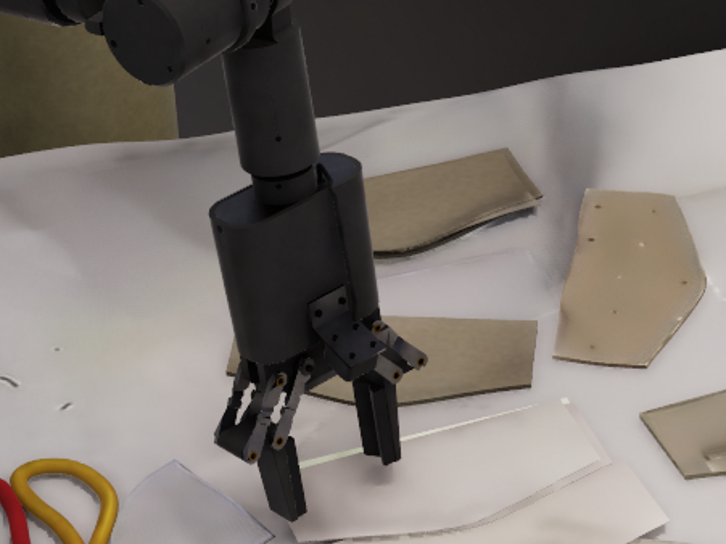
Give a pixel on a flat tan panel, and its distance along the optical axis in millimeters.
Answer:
(622, 253), 1966 millimeters

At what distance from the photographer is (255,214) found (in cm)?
164.0

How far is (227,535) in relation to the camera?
1.76 m

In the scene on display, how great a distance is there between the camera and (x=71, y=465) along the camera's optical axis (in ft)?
5.92

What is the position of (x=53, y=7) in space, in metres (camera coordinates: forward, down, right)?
(1.624, -0.150, -0.175)

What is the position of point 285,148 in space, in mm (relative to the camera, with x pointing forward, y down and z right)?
(1624, -70, -44)

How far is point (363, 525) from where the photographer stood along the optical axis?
1.75 metres

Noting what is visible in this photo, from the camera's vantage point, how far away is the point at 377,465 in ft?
5.89

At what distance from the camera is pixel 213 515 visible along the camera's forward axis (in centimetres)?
177.2

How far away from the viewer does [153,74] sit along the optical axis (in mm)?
1543

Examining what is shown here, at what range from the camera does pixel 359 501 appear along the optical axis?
1769 mm

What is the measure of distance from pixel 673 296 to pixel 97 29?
53.1 centimetres
